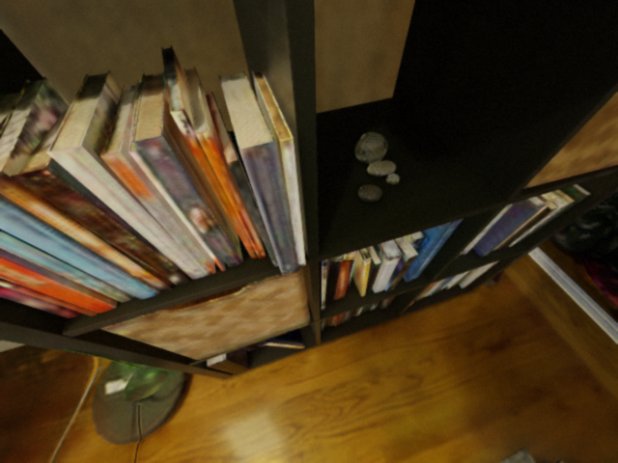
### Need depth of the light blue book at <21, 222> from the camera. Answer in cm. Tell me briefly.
Looks like 18.6 cm.

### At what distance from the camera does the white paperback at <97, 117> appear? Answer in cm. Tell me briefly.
That's 19.2 cm.

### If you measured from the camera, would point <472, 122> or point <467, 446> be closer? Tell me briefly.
Point <472, 122> is the nearer one.

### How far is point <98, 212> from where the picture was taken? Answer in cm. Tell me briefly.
20.3 cm or so.

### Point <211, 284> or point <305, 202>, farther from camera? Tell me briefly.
That would be point <211, 284>.

